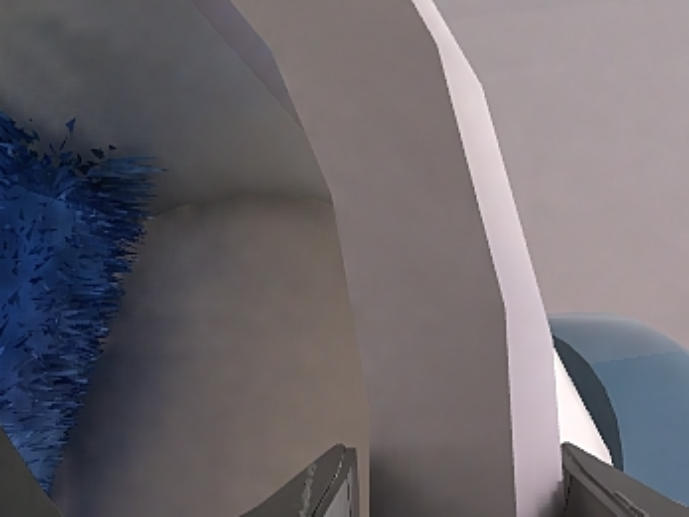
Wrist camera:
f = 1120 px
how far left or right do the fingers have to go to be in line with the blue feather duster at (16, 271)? left by 10.7 cm
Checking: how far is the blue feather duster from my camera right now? 28.7 cm
